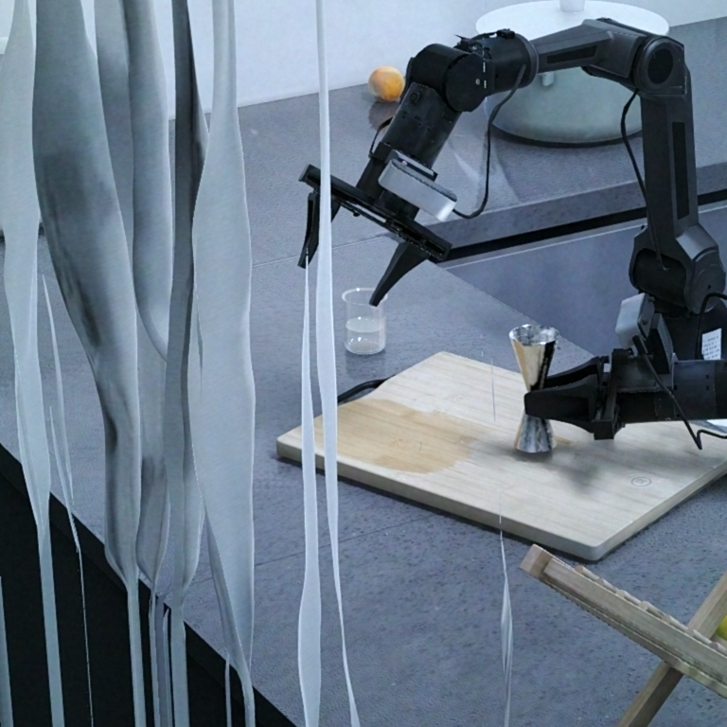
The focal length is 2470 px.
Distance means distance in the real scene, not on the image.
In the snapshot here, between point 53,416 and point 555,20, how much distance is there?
108.0 cm

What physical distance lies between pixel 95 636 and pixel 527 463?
0.444m

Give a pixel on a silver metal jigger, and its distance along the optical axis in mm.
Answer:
(529, 344), 2296 mm

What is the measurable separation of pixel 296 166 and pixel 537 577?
64.44 inches

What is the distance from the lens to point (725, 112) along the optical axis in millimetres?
3398

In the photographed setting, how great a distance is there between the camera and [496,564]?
7.213 ft

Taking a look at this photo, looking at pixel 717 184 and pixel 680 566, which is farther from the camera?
pixel 717 184

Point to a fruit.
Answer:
(386, 79)

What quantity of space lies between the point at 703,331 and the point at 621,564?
595 millimetres

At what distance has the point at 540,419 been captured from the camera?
2.339 metres

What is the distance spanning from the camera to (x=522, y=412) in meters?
2.452

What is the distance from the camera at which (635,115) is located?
326.6cm

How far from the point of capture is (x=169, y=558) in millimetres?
2219

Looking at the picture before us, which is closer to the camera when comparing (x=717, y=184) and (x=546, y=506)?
(x=546, y=506)

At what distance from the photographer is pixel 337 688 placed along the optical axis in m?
2.007

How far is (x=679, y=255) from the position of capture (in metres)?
2.677

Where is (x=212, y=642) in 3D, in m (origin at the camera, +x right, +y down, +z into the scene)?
(-0.127, 0.235, 2.080)

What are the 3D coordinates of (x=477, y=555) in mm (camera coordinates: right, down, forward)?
(103, 172, 2216)

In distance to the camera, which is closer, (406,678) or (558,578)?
(558,578)

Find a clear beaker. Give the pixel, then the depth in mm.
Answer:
(367,319), 2618 mm

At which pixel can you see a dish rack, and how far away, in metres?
(692, 650), 1.534 metres
